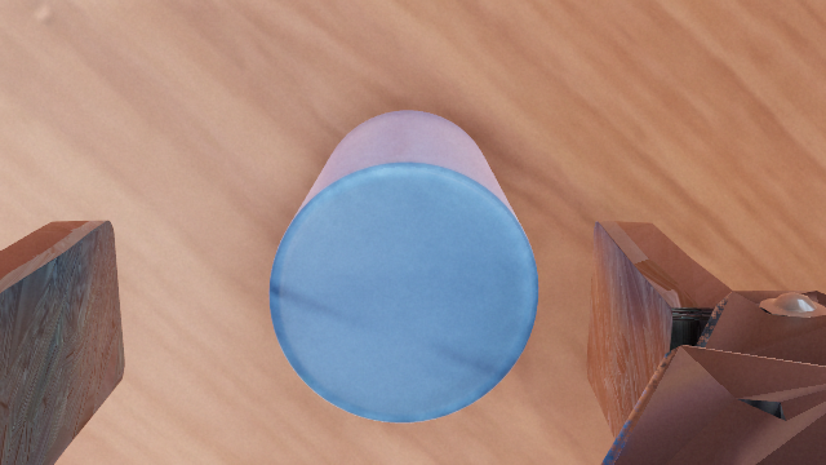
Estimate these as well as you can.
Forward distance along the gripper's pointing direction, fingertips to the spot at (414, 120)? About 0.8 in.
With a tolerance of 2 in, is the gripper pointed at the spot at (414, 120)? Yes.
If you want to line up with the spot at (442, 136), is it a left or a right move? Right.
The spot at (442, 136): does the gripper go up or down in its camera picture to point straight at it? Up.
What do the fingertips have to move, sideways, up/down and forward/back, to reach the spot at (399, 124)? Right 0.2 in; up 0.8 in; forward 0.6 in.
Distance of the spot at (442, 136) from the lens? About 4.9 in.
